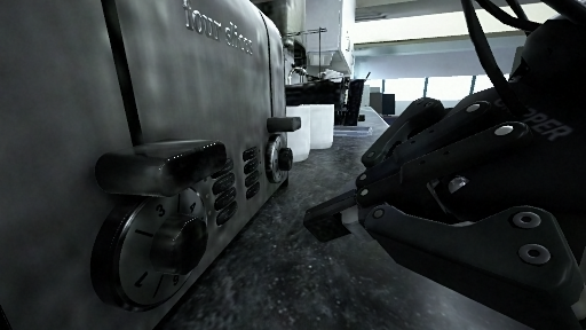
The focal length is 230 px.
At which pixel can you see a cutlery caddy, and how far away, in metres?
(356, 101), 0.767 metres

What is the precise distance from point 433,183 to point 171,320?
136 mm

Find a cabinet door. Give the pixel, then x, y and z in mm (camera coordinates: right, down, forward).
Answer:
(341, 9), at (344, -1098, 1597)

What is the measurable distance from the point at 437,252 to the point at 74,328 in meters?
0.109

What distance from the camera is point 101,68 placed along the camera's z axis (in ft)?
0.225

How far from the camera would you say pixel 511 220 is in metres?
0.063

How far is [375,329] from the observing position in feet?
0.340

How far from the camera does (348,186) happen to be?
137mm

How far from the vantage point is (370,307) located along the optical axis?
0.375 feet

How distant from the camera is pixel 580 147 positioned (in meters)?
0.065

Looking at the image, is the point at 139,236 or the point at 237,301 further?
the point at 237,301

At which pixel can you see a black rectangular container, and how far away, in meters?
(306, 93), 0.814 meters

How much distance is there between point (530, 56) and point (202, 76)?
0.143 meters

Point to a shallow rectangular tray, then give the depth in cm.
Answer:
[346,128], 76.2 cm

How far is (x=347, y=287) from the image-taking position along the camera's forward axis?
0.127 m

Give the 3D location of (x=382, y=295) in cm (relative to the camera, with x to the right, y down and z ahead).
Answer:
(4.8, 7.0, 12.2)

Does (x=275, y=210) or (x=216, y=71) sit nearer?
(x=216, y=71)

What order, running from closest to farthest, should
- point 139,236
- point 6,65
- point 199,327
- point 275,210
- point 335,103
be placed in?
1. point 6,65
2. point 139,236
3. point 199,327
4. point 275,210
5. point 335,103

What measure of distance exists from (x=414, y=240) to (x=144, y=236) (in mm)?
91

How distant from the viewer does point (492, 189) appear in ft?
0.246

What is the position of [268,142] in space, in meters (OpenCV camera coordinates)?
(-0.022, -0.020, 0.202)
